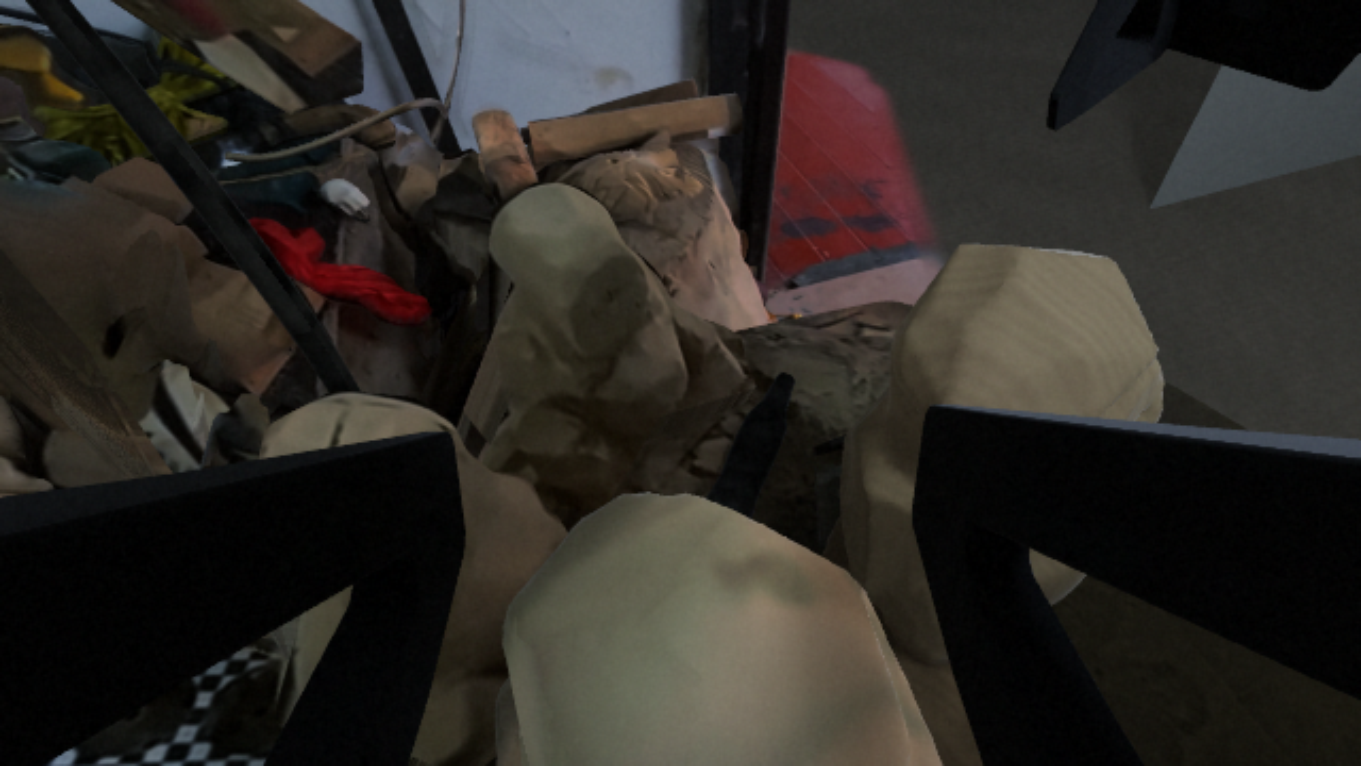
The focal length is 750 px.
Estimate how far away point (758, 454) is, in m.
0.348
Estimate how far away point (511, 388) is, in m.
0.334
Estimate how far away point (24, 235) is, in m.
0.477
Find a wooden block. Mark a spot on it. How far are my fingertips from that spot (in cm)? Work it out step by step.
Where the fingertips would meet: at (687, 475), depth ≈ 8.1 cm
Wooden block: at (711, 122), depth ≈ 78.6 cm
Ahead = object depth - fingertip depth = 78.6 - 8.1 = 70.5 cm
Right of the fingertips ≈ 3.2 cm
Down from the fingertips ≈ -28.5 cm
Distance = sqrt(ahead^2 + right^2 + down^2) = sqrt(70.5^2 + 3.2^2 + (-28.5)^2) = 76.1 cm
